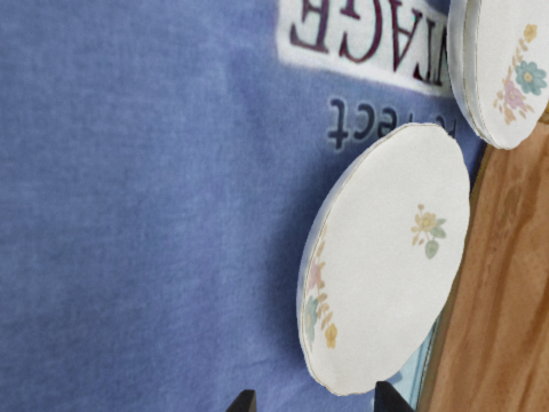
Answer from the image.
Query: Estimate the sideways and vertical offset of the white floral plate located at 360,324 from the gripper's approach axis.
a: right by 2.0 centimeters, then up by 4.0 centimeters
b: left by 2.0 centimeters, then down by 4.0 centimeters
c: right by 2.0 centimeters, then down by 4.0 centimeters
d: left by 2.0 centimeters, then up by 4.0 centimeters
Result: c
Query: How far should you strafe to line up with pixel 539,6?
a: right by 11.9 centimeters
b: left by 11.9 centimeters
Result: a
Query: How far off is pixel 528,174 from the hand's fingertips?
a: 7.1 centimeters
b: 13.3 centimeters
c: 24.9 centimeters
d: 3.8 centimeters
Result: c
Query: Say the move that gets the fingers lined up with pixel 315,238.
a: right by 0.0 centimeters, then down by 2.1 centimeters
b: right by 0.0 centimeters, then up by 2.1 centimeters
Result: b
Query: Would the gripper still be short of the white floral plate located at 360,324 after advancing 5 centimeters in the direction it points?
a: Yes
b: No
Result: a
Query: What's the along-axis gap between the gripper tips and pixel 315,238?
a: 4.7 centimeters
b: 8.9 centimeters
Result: a
